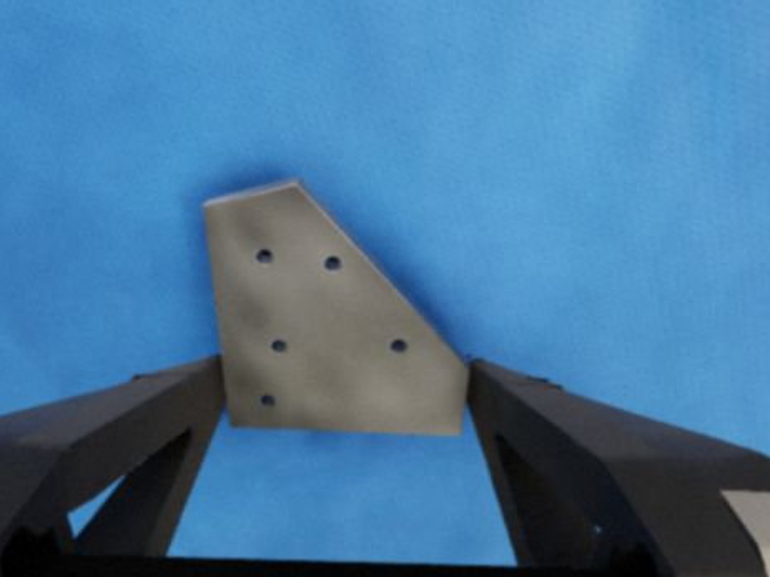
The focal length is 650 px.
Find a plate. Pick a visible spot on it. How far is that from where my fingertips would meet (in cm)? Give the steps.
Where the fingertips would meet: pixel (345, 368), depth ≈ 16.3 cm
Plate: pixel (293, 303), depth ≈ 14.8 cm
Ahead = object depth − fingertip depth = 14.8 − 16.3 = -1.5 cm
Right of the fingertips ≈ -1.2 cm
Down from the fingertips ≈ -1.6 cm
Total distance = √(ahead² + right² + down²) = √((-1.5)² + (-1.2)² + (-1.6)²) = 2.5 cm
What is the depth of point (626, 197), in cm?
14.8
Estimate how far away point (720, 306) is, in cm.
16.2
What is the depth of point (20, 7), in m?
0.13
